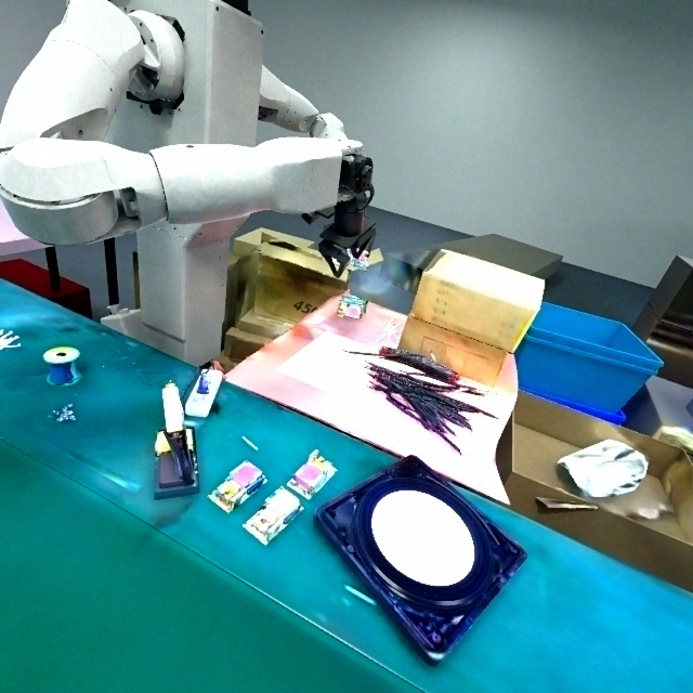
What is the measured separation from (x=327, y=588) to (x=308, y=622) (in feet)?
0.164

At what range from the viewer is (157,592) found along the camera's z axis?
50.9 centimetres

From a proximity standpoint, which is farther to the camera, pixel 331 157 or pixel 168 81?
pixel 168 81

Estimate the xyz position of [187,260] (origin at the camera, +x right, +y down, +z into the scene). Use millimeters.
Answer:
(-402, -218, 1006)

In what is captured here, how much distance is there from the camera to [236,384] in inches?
35.91

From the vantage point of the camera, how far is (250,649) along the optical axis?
1.565 ft

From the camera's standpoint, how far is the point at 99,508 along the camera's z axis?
59.0 cm

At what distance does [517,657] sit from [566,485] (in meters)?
0.770

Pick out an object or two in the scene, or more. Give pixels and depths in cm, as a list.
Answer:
- cardboard box [469,300]: 103.8 cm
- dark blue square tray [406,524]: 63.6 cm
- circuit board [290,506]: 63.0 cm
- white sheet [344,377]: 102.1 cm
- white bag [619,469]: 120.4 cm

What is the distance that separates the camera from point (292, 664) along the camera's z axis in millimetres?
473

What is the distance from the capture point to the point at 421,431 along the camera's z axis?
0.886 meters

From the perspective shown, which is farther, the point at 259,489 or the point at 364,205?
the point at 364,205

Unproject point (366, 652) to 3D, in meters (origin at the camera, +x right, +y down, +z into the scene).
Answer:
(0.025, 0.383, 0.497)

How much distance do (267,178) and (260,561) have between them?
0.555 m

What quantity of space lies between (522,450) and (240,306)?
1.651m

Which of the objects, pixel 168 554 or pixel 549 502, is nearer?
pixel 168 554

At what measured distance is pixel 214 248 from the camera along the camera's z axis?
108.6 centimetres

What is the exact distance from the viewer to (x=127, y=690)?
422 millimetres
